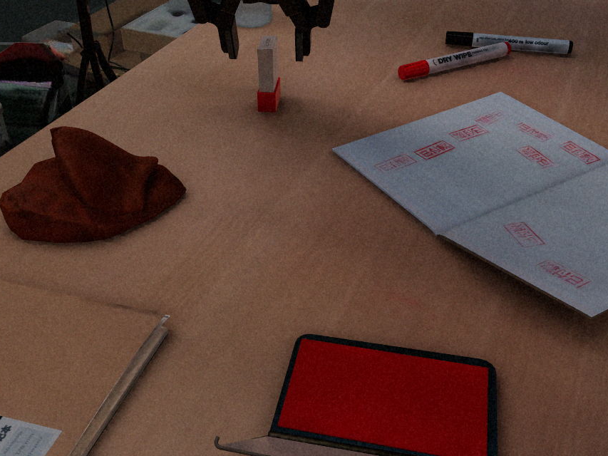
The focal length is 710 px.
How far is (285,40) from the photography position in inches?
33.72

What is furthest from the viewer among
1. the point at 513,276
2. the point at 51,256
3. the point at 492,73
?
the point at 492,73

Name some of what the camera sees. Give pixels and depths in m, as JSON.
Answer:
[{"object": "small stamp", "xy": [268, 63], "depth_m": 0.681}, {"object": "black-capped marker", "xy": [544, 45], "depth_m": 0.818}, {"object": "brown cloth", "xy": [98, 189], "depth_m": 0.551}, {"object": "red-capped marker", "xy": [485, 54], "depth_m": 0.797}, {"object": "booklet", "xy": [473, 174], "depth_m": 0.613}]

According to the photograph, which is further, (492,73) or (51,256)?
(492,73)

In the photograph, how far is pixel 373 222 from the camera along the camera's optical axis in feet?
1.858

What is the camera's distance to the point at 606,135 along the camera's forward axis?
677 mm

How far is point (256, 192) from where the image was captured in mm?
601

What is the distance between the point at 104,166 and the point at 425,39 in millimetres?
463

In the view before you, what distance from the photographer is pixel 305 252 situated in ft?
1.760

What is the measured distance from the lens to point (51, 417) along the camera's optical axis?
0.406 metres

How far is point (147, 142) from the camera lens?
66.6 cm

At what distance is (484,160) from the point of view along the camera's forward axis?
63.1 centimetres

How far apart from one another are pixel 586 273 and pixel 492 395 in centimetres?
12.0

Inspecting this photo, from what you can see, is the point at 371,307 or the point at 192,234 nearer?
the point at 371,307

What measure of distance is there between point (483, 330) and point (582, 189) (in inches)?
7.45

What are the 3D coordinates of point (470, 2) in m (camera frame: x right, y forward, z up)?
(0.227, 0.962, 0.307)

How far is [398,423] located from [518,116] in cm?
40.0

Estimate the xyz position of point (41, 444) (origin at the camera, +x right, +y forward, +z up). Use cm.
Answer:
(-14.5, 39.2, -11.9)
